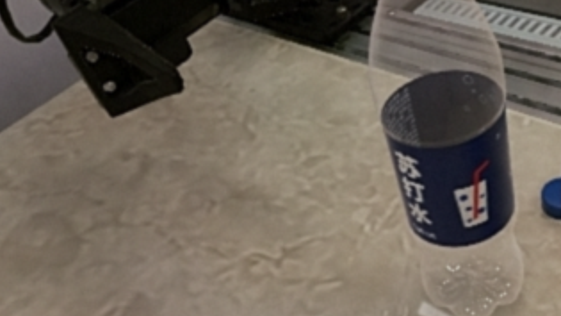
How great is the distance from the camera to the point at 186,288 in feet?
1.567

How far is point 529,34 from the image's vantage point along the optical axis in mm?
587

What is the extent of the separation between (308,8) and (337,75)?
123mm

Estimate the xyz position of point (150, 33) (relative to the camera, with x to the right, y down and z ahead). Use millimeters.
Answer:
(-80, -78, 458)

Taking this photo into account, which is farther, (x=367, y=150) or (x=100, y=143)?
(x=100, y=143)

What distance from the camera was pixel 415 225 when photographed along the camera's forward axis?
34.2 cm

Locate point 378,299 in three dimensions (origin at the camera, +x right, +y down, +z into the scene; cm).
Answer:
(6.1, 8.8, 41.5)

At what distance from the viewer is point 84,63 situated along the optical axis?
419mm

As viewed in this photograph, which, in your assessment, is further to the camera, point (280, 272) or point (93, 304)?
point (93, 304)

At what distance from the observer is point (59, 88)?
2.769 ft

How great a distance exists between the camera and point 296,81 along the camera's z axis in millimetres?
637

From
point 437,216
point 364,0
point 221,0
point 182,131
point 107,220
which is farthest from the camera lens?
point 364,0

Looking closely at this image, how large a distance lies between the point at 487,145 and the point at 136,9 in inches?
9.83

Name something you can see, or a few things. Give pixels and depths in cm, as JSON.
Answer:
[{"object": "clear bottle", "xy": [471, 241], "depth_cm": 32.9}]

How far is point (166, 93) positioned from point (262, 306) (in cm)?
14.8

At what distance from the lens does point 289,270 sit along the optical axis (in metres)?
0.459

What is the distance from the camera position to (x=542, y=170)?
453 mm

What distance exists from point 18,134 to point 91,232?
203 millimetres
